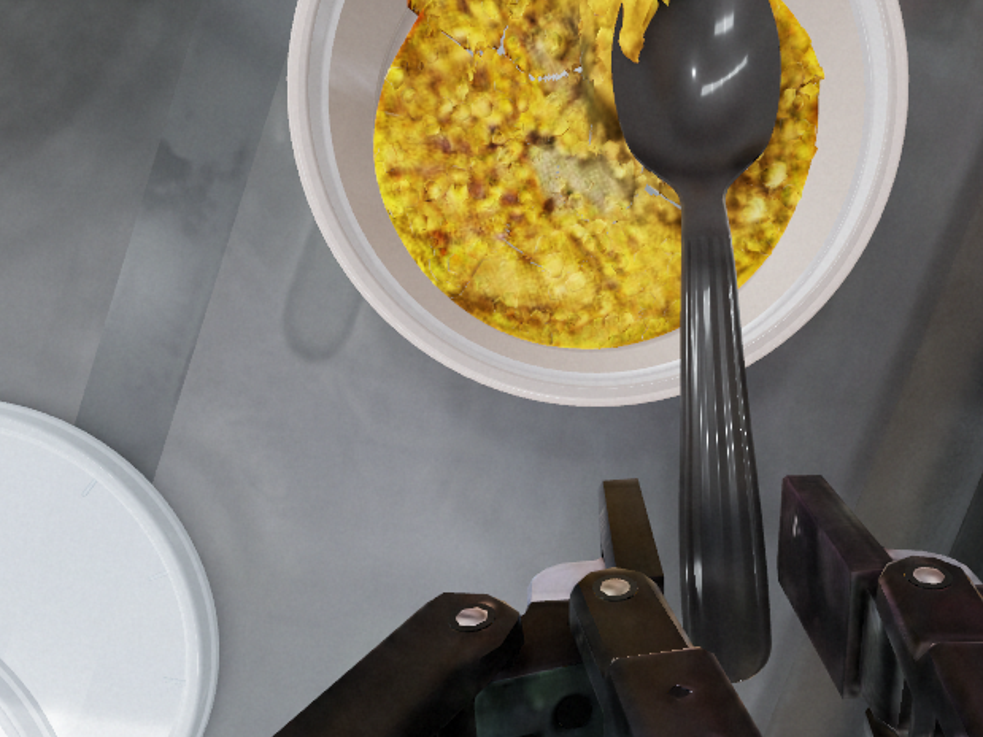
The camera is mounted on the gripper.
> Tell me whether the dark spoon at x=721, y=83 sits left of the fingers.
no
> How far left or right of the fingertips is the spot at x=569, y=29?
Just about 22 mm left.
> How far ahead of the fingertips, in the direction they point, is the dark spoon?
About 63 mm along the axis.
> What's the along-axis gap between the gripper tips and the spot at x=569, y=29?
75 mm forward.
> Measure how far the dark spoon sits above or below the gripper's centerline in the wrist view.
I'd say 75 mm up.
